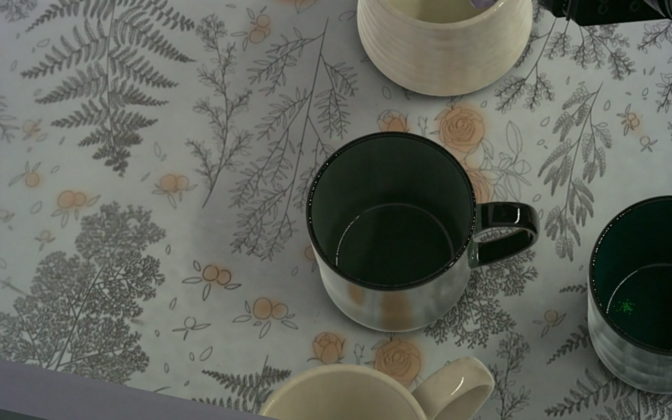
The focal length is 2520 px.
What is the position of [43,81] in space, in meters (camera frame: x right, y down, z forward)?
(-0.172, -0.075, 1.479)

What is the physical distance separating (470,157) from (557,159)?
0.164 feet

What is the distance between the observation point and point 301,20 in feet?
4.868

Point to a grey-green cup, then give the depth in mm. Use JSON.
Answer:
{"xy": [400, 261], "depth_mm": 1418}

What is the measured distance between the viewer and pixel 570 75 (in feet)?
4.795

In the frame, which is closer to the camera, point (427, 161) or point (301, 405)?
point (301, 405)

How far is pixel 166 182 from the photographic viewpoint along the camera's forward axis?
57.16 inches

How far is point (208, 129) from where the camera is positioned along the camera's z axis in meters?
1.462

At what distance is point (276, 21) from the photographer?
1484 mm

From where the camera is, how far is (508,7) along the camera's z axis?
1.394 metres

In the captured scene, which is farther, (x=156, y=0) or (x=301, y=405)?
(x=156, y=0)

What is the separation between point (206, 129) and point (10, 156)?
115 mm

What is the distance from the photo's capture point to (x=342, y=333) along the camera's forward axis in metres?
1.413

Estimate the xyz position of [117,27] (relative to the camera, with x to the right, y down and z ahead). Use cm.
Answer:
(-12.9, -10.8, 148.9)

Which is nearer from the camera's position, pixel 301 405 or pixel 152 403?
pixel 152 403

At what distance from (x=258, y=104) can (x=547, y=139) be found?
0.169 m

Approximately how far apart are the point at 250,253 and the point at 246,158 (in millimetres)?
59

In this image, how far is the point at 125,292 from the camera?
1.429m
